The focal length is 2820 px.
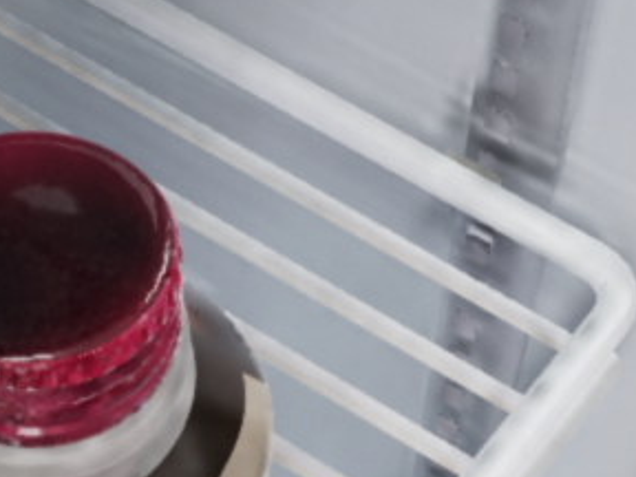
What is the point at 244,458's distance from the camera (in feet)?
1.26

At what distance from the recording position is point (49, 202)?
0.36 meters

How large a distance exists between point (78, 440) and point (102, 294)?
21mm

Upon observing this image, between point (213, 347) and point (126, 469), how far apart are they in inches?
1.03

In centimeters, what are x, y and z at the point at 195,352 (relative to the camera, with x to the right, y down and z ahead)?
(-1.7, 1.5, 38.4)

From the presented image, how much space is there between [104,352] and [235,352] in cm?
4.7

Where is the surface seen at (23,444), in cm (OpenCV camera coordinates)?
(-3.8, 2.6, 35.8)

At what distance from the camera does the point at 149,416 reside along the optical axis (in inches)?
14.39

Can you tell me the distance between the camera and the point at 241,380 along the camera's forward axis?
15.33 inches

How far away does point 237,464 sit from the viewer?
1.258ft

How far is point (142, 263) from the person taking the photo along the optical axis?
13.92 inches

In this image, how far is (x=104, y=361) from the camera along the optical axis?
349 mm

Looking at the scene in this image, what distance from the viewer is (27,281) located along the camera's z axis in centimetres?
35.1

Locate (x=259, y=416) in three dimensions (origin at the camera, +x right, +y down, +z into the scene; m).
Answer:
(-0.008, 0.025, 0.389)

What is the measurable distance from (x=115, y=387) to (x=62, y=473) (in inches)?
0.58

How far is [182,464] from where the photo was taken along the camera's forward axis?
0.38 m
